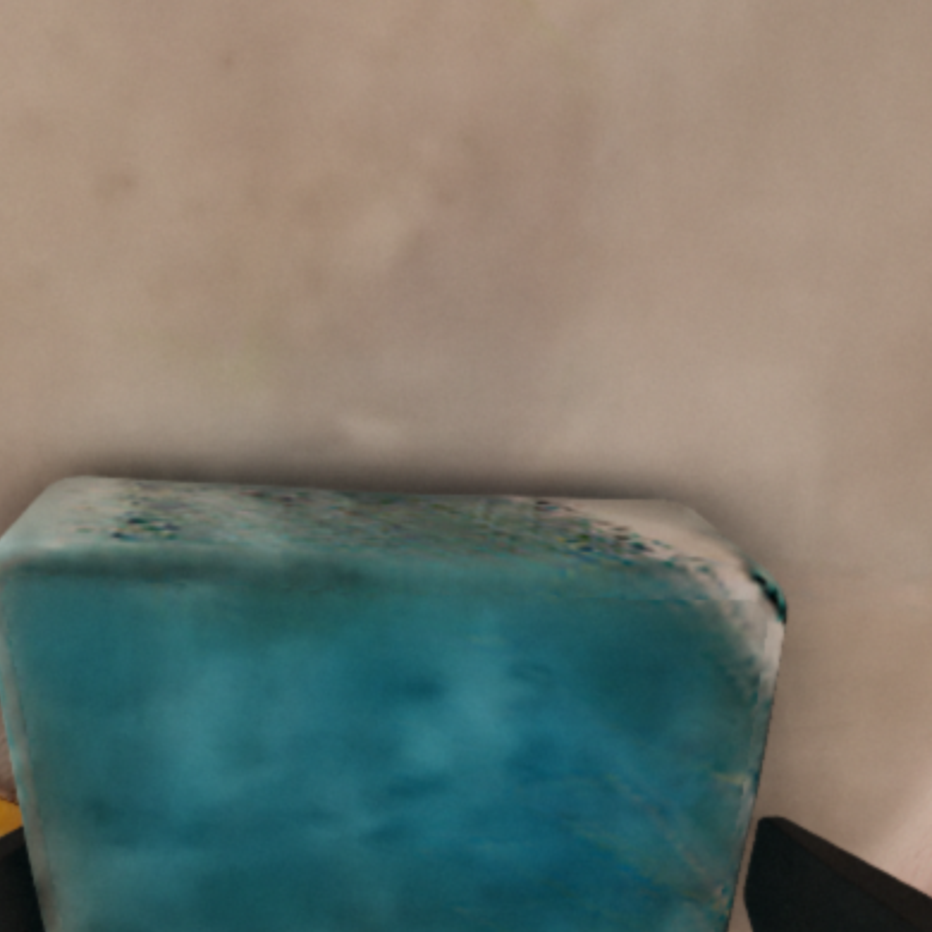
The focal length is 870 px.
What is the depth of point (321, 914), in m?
0.097
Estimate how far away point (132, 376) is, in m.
0.096
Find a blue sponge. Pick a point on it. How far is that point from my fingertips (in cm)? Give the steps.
Where the fingertips would meet: at (412, 852), depth: about 11.5 cm
Blue sponge: at (491, 880), depth: about 9.6 cm
Forward = object depth - fingertip depth = 9.6 - 11.5 = -1.9 cm
Right of the fingertips: about 0.9 cm
Down from the fingertips: about -0.3 cm
Total distance = sqrt(forward^2 + right^2 + down^2) = sqrt((-1.9)^2 + 0.9^2 + (-0.3)^2) = 2.1 cm
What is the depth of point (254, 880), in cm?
9.5
